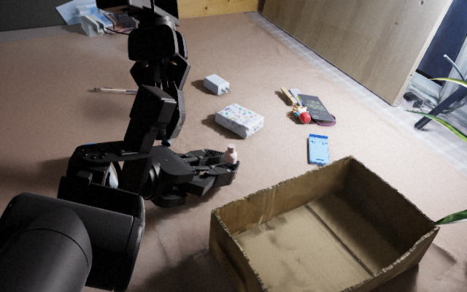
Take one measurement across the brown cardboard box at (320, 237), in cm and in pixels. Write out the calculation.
Physical size: about 27.5 cm
Endpoints: (227, 275), (411, 201)
Size in the image = sqrt((411 - 227)^2 + (275 - 201)^2) = 198 px
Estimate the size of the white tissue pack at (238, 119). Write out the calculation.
Physical size: about 8.2 cm
Endpoints: (221, 110), (258, 129)
Size in the image = sqrt((258 - 221)^2 + (129 - 110)^2) = 42 px
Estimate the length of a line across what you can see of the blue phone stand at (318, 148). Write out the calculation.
Physical size: about 3.8 cm
Endpoints: (308, 149), (328, 148)
Size in the image = sqrt((328 - 308)^2 + (149 - 148)^2) = 20 px
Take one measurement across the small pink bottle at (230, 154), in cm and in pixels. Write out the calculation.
Physical size: about 3.1 cm
Endpoints: (229, 163), (232, 143)
Size in the image = sqrt((232 - 229)^2 + (163 - 143)^2) = 20 px
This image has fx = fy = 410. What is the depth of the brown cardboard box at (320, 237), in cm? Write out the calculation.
Distance from the camera = focal length * physical size / size in the image = 410 * 27.5 / 198 = 56.9 cm
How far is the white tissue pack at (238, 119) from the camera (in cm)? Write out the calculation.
Distance from the camera = focal length * physical size / size in the image = 410 * 8.2 / 42 = 80.0 cm
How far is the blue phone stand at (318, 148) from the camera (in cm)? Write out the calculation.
Distance from the camera = focal length * physical size / size in the image = 410 * 3.8 / 20 = 77.9 cm
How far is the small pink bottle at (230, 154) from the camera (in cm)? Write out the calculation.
Distance from the camera = focal length * physical size / size in the image = 410 * 3.1 / 20 = 63.5 cm
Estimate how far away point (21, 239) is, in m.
0.321
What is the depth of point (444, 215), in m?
0.656
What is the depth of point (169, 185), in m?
0.542
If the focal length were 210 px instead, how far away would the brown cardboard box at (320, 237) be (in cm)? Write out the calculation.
Distance from the camera = focal length * physical size / size in the image = 210 * 27.5 / 198 = 29.2 cm
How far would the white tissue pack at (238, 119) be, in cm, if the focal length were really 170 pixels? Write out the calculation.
Distance from the camera = focal length * physical size / size in the image = 170 * 8.2 / 42 = 33.2 cm
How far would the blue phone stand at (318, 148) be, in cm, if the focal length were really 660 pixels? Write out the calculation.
Distance from the camera = focal length * physical size / size in the image = 660 * 3.8 / 20 = 125.4 cm
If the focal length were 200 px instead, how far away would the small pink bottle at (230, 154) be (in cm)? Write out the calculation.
Distance from the camera = focal length * physical size / size in the image = 200 * 3.1 / 20 = 31.0 cm
